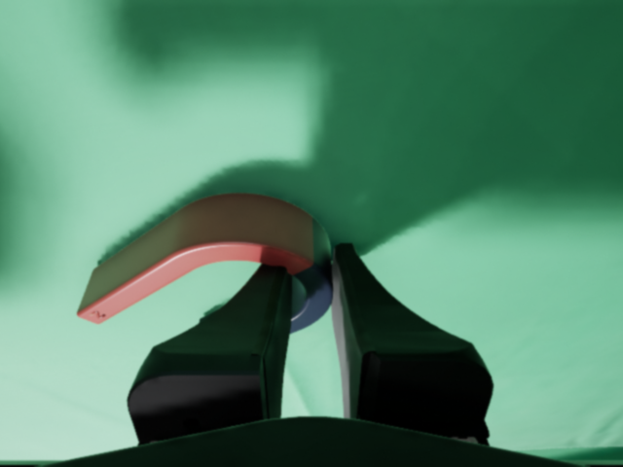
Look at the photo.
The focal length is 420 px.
Prompt: closest to cam between the point at <199, 340> and the magnet at <161, 249>? Tell me briefly.
Response: The point at <199, 340>, I think.

Prompt: Estimate the real-world distance between the point at <330, 289> and the magnet at <161, 249>. I need it in centimeters. Tell me briefly.
Response: Around 5.3 cm, point to point.

Prompt: Not the pixel distance, the real one: how far is the point at <198, 332> from the point at <84, 464> in centimeters? Tell me briefly.
Response: Best guess: 3.0 cm.

Prompt: Need the closer of the point at <338, 281> and the point at <84, 464> to the camera. Tell me briefly.
Response: The point at <84, 464>, by the look of it.

Prompt: Straight-line distance, the point at <186, 427> to the point at <199, 340> in centimeters? Tell me briefly.
Response: About 1.6 cm apart.

Prompt: More than 20 cm between the camera and the point at <261, 319>?
Response: No.

Prompt: Compute the depth of the point at <198, 332> in camera coordinates. I need it in centimeters. Answer in a sentence.
Response: It's roughly 8.8 cm from the lens.

Prompt: Compute the depth of the point at <330, 289> in camera coordinates. I need it in centimeters. Tell me briefly.
Response: Maybe 13.4 cm.

